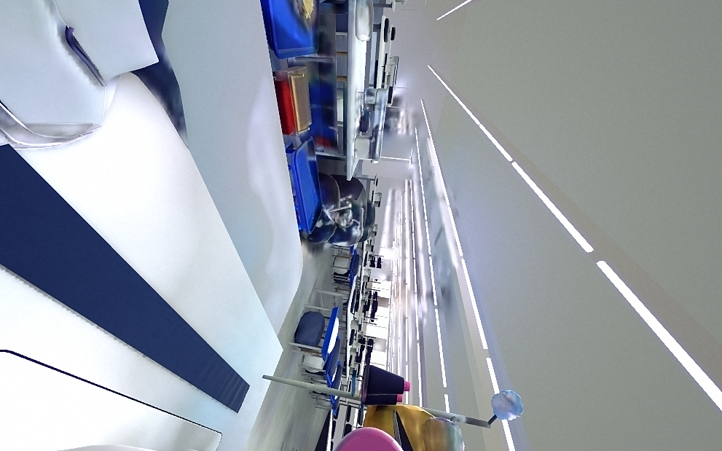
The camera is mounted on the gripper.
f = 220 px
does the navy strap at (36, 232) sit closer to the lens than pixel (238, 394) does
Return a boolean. True
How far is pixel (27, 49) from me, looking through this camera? 15.7 cm.
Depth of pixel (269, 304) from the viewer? 69.8 cm.
